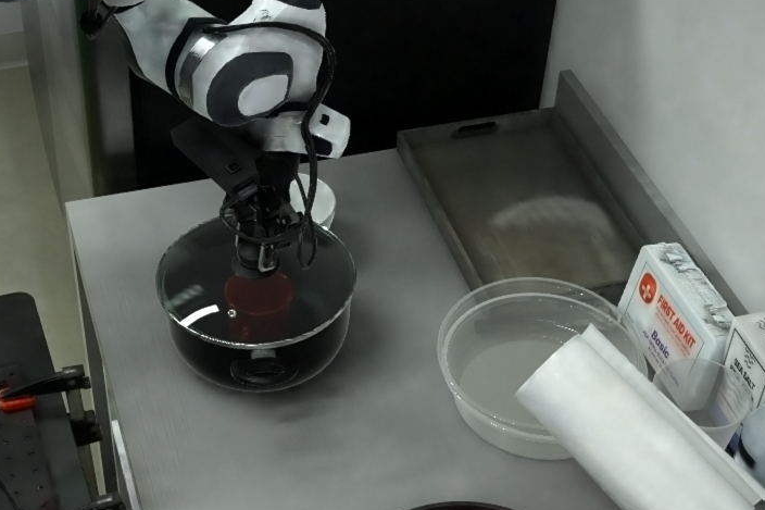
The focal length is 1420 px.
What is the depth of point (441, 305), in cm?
196.6
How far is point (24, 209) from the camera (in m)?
3.52
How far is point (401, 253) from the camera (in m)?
2.04
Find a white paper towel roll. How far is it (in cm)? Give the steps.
Position in the image: (630, 432)
Edge pixels: (600, 487), (678, 409)
Span in pixels = √((678 - 600)² + (487 - 409)²) = 110 px
Physical span ≈ 13.1 cm
Depth = focal length × physical span / span in pixels = 1420 × 13.1 / 110 = 169.1 cm
